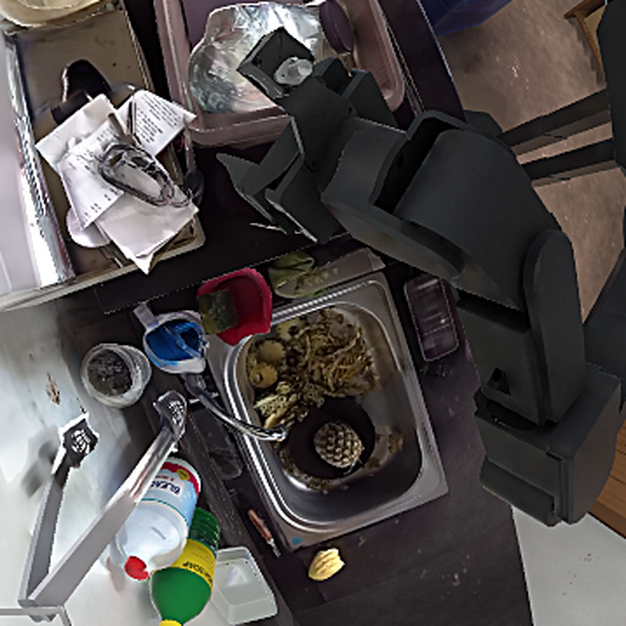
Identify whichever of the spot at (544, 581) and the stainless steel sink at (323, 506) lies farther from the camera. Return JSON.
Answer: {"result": "spot at (544, 581)"}
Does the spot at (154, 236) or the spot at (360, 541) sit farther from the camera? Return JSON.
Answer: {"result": "spot at (360, 541)"}
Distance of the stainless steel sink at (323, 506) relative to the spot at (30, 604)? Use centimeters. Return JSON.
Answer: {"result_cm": 86.5}
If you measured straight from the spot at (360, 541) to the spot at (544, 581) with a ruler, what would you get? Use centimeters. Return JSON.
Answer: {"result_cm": 115.4}
